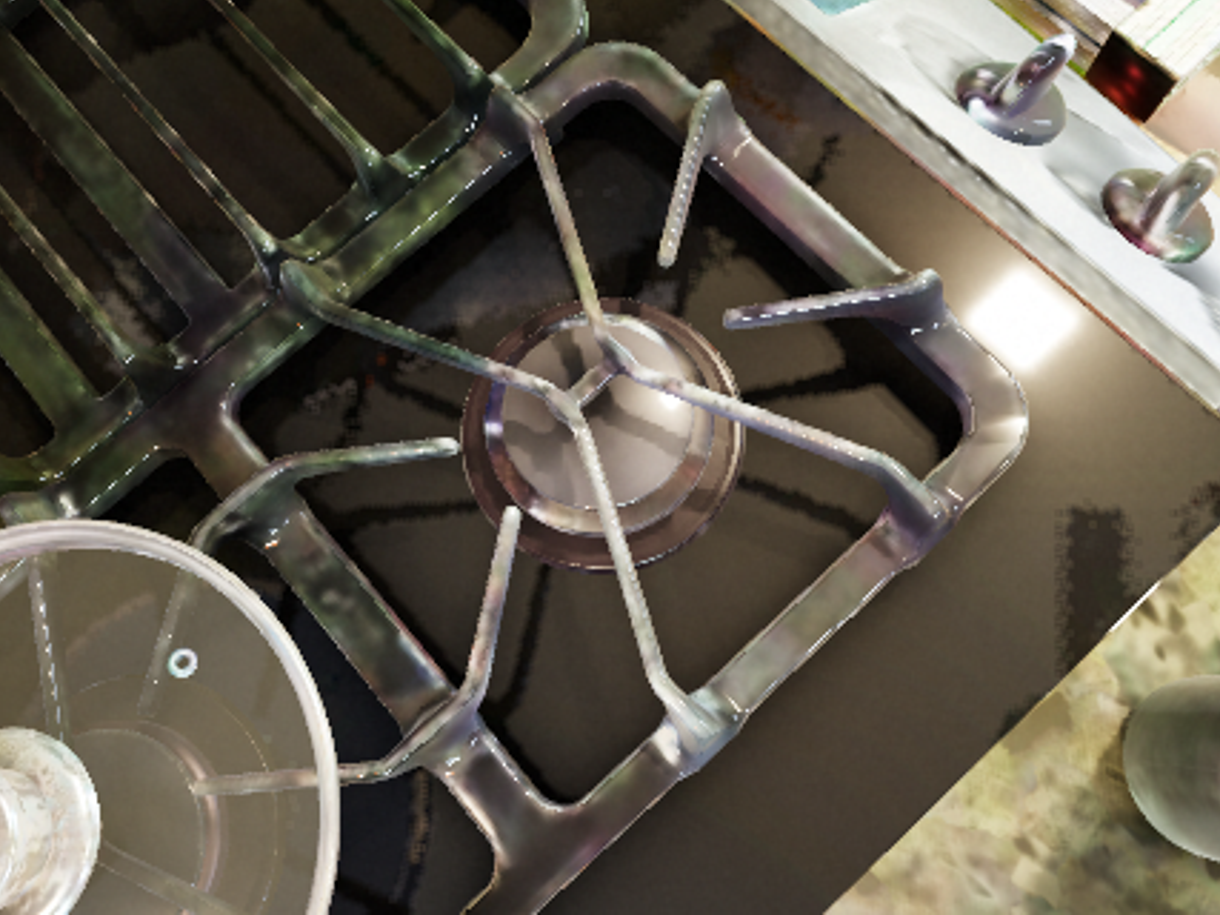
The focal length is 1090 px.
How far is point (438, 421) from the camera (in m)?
0.427
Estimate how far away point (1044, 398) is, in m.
0.402
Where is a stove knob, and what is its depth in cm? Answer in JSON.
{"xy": [995, 92], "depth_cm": 44.0}
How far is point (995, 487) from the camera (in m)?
0.395
